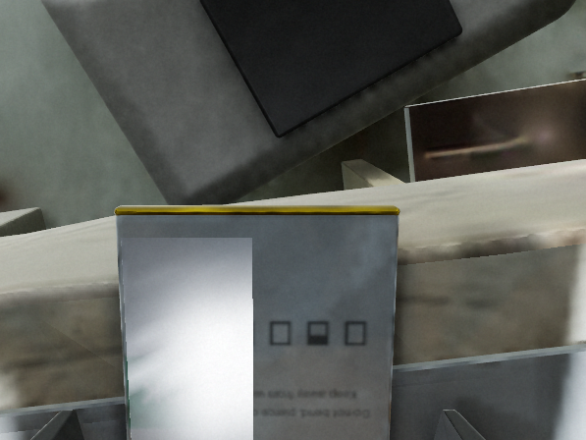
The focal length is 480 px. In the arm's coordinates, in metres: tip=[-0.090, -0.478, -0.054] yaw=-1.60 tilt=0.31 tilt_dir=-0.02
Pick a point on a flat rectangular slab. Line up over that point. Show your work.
Flat rectangular slab: pixel (210, 394)
Where the gripper would land: (259, 410)
Gap right in the image: about -0.012 m
Gap up in the image: about 0.006 m
Image right, in the arm's axes = (cos(yaw), sin(yaw)) = (cos(-1.60), sin(-1.60)) = (-0.029, -1.000)
Image up, in the arm's axes = (-sin(yaw), cos(yaw)) = (1.000, -0.029)
Move = gap right * image right + gap up * image up = -0.012 * (-0.029, -1.000) + 0.006 * (1.000, -0.029) = (0.006, 0.012) m
Target = tip + move = (-0.090, -0.478) + (0.006, 0.012) = (-0.084, -0.466) m
Distance to move = sqrt(0.006^2 + 0.012^2) = 0.013 m
Lined up before the move (within 0.02 m)? 0.013 < 0.02, so yes
